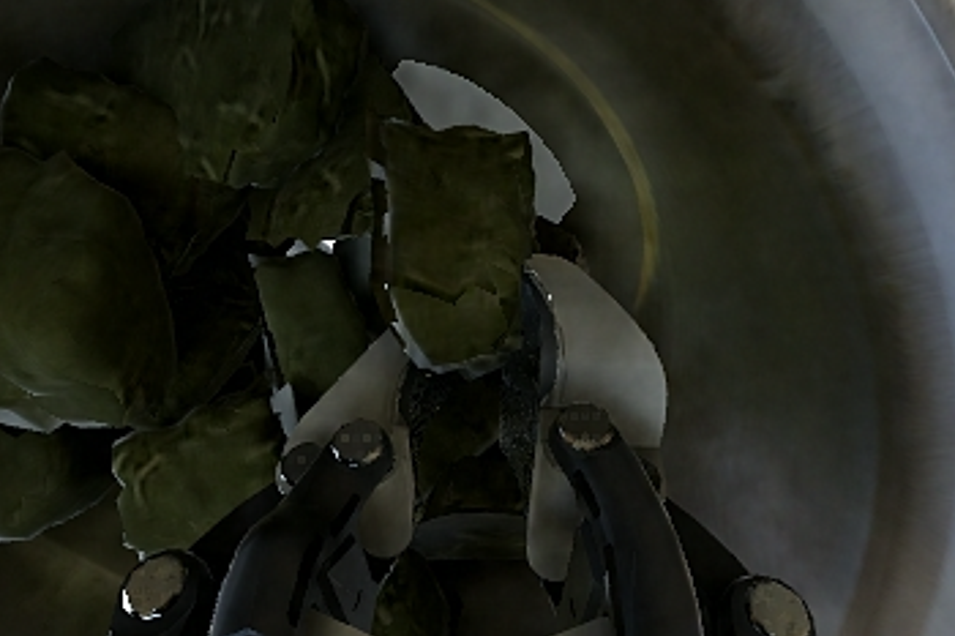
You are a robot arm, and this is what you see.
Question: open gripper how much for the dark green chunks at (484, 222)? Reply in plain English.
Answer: It's about 1.1in across.

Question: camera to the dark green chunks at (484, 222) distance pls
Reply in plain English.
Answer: The camera is 4.0in from the dark green chunks at (484, 222).

